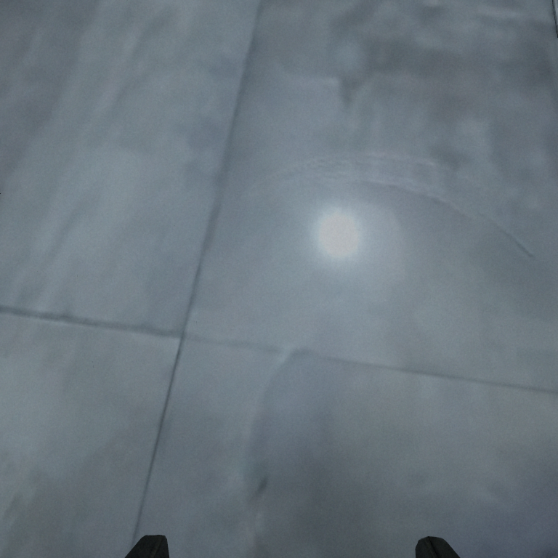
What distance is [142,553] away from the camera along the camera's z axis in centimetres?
8.0

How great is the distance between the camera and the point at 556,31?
2.236ft

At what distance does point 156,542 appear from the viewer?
0.275ft

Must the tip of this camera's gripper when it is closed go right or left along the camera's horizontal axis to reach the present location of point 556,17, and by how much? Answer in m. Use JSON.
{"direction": "right", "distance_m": 0.456}

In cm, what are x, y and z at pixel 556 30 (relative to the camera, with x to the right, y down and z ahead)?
(45.2, -40.4, 68.2)

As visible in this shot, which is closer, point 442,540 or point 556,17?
point 442,540

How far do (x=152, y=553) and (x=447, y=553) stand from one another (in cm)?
5.7

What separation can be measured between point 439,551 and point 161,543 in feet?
0.179

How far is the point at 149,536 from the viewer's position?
0.086 m

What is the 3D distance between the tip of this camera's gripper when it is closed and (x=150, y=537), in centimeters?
3.0

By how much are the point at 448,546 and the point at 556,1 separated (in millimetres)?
926

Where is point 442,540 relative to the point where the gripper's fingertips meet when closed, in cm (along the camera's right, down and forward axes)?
(3.0, -0.6, -0.4)

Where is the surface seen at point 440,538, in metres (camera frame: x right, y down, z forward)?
(0.033, 0.053, 0.086)

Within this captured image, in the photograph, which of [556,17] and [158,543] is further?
[556,17]

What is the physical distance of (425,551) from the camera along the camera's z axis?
83mm

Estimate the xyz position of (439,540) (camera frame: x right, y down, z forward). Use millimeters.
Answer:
(32, 53, 85)

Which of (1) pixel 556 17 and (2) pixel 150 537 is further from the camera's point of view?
(1) pixel 556 17

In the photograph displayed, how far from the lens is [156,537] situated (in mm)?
86

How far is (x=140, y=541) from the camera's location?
84 mm

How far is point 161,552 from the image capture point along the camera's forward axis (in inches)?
3.29

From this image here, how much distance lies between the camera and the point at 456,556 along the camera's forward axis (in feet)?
0.264
